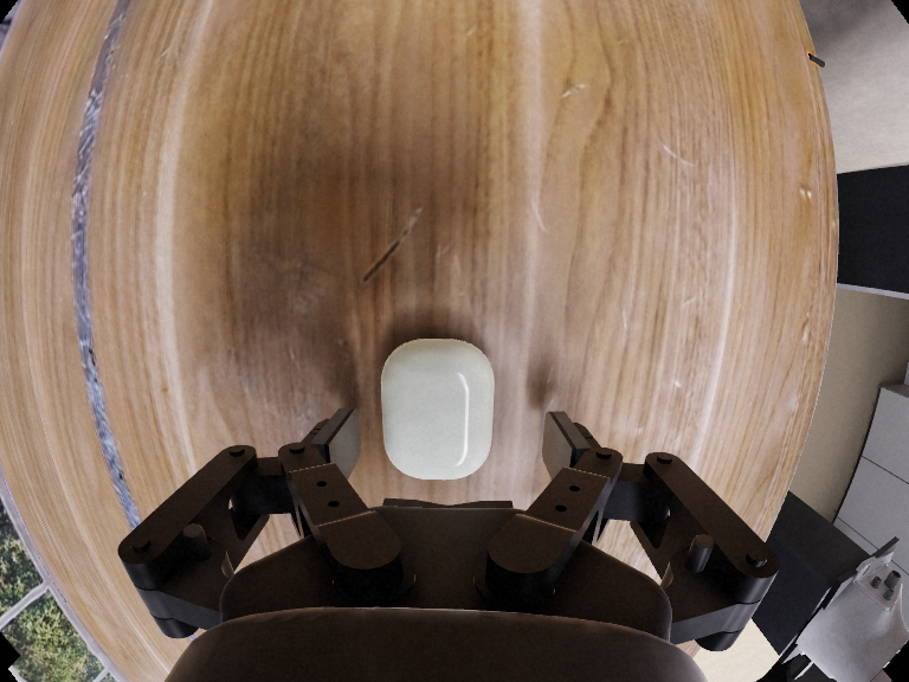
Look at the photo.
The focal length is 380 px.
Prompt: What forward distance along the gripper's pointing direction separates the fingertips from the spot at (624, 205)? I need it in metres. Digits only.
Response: 0.015

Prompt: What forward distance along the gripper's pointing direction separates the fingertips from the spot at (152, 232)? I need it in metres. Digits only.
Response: 0.009

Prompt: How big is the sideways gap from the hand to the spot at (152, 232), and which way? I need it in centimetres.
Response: left: 15.3

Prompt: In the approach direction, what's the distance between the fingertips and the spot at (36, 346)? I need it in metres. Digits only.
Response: 0.006

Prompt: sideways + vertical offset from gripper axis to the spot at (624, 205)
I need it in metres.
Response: right: 0.076 and up: 0.095

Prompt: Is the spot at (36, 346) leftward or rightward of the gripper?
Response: left

